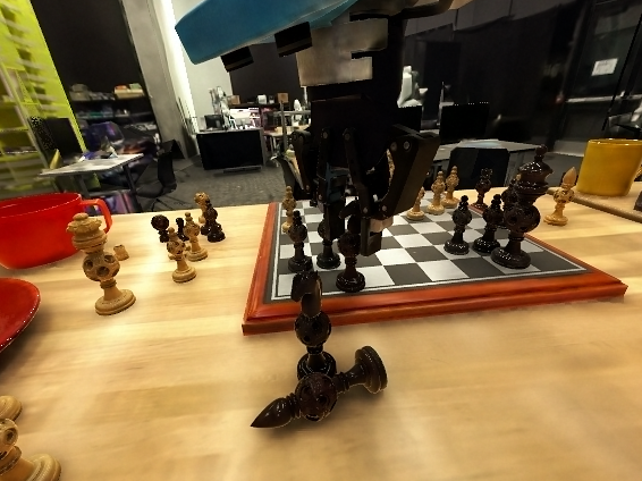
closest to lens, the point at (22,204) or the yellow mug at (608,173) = the point at (22,204)
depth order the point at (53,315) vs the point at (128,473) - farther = the point at (53,315)
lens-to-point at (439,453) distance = 162 millimeters
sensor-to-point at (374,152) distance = 204 millimeters
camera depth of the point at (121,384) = 214 millimeters
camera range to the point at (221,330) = 263 millimeters
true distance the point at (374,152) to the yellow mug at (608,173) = 628 millimeters
